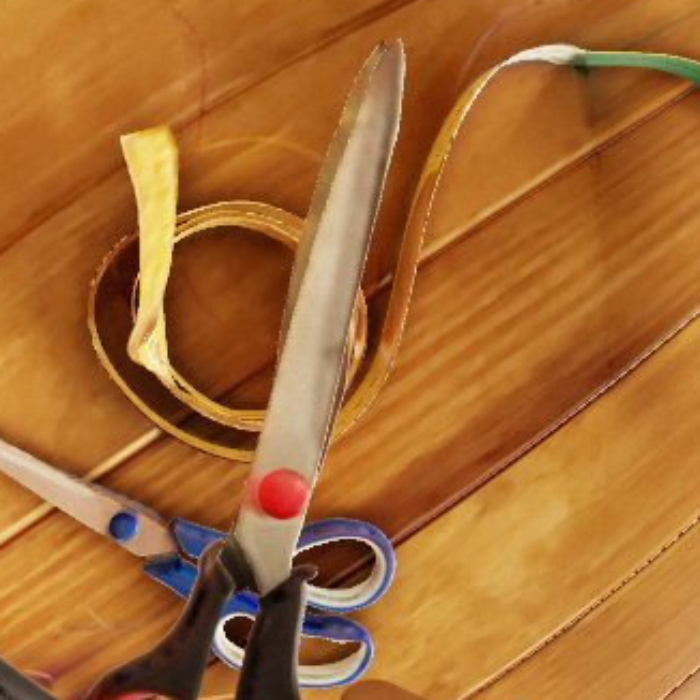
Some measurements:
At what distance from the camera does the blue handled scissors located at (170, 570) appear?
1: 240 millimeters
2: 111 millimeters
1

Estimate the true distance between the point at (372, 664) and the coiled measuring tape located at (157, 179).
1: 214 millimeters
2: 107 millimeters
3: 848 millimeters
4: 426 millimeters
1

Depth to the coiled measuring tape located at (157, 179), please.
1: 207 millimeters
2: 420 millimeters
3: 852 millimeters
1

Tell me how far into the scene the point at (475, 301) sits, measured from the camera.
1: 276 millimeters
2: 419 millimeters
1

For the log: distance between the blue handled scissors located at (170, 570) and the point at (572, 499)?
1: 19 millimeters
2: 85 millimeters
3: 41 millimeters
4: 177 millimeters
4

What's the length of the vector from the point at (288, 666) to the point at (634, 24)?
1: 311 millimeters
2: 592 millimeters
1

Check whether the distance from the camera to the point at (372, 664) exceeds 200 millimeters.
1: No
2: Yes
2

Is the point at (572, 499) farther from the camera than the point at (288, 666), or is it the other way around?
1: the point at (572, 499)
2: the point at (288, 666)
1

